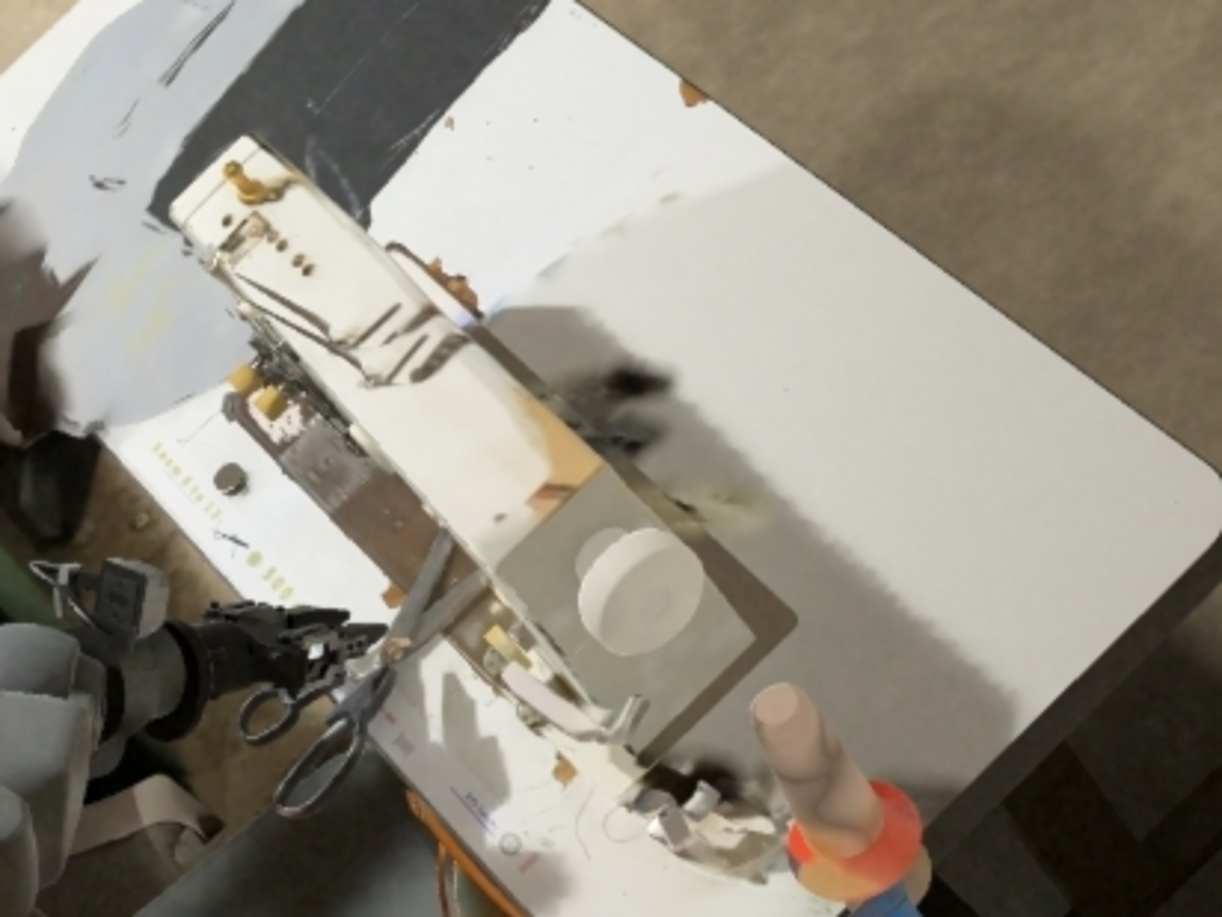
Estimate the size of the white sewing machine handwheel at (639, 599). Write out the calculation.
Actual size ≈ 7.7 cm
Opposite edges: (639, 531), (639, 652)
Apparent size = 652 - 531 = 121 px
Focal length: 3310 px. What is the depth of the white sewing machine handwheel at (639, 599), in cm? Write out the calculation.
Depth = focal length · actual size / apparent size = 3310 · 7.7 / 121 = 210.6 cm
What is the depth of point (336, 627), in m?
2.193
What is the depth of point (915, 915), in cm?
195.6
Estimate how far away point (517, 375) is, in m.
2.381
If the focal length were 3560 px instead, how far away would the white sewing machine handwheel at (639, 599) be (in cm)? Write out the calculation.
Depth = focal length · actual size / apparent size = 3560 · 7.7 / 121 = 226.5 cm
